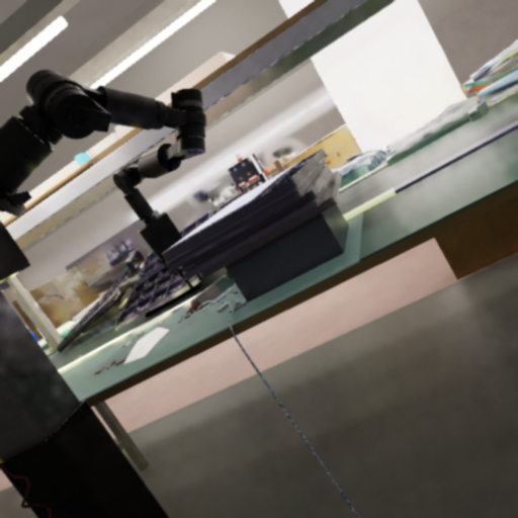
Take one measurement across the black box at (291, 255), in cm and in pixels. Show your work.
True size ≈ 10.0 cm
Endpoints: (281, 235), (302, 274)
Apparent size = sqrt((302 - 281)^2 + (274 - 235)^2) = 44 px
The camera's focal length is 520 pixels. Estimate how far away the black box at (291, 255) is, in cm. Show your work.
Depth = focal length * true size / apparent size = 520 * 10.0 / 44 = 118.2 cm
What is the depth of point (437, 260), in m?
3.033
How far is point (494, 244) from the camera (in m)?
2.548
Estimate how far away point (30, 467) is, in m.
1.058
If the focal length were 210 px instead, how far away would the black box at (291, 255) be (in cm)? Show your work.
Depth = focal length * true size / apparent size = 210 * 10.0 / 44 = 47.7 cm
